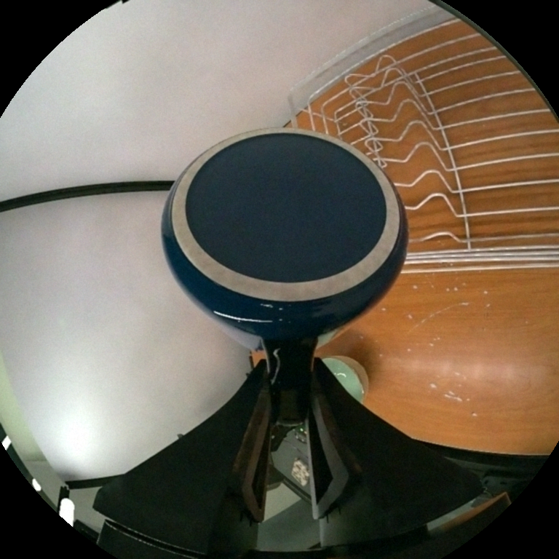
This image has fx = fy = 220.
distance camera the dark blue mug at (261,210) approximately 6 cm
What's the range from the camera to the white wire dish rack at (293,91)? approximately 27 cm
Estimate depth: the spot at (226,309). approximately 5 cm
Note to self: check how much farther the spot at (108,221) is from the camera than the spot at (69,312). approximately 9 cm
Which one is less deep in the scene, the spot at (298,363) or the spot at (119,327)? the spot at (298,363)
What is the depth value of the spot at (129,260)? approximately 60 cm
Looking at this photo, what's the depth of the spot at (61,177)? approximately 38 cm
